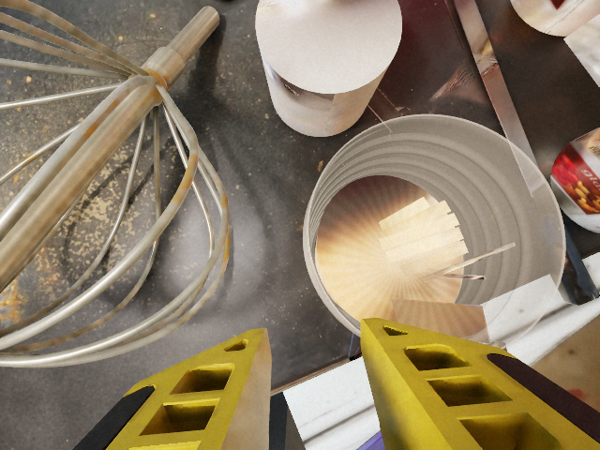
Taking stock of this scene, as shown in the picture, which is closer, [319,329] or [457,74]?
[319,329]

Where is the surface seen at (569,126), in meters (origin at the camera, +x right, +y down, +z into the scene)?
(0.326, -0.120, 0.360)

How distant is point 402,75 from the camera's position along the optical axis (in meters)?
0.364

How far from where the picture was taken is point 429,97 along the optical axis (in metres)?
0.362

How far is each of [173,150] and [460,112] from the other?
34.9 centimetres

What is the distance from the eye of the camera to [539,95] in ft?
1.191

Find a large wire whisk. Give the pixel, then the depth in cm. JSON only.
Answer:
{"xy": [39, 225], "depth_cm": 20.6}

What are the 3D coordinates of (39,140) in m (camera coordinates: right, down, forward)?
(-0.311, -0.102, 0.356)

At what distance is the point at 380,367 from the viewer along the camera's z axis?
2.98 inches

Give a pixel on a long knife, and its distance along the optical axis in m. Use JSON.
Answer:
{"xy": [479, 36], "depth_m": 0.364}

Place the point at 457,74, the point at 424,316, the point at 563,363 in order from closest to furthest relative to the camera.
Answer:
the point at 424,316, the point at 457,74, the point at 563,363

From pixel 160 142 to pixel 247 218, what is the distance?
0.140m

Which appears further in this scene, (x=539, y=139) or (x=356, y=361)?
(x=356, y=361)

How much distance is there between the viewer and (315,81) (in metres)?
0.251

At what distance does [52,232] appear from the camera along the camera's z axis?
0.326 m

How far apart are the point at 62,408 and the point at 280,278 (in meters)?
0.283

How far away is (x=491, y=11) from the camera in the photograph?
371mm

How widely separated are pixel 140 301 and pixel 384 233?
284 millimetres

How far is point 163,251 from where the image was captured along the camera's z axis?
347mm
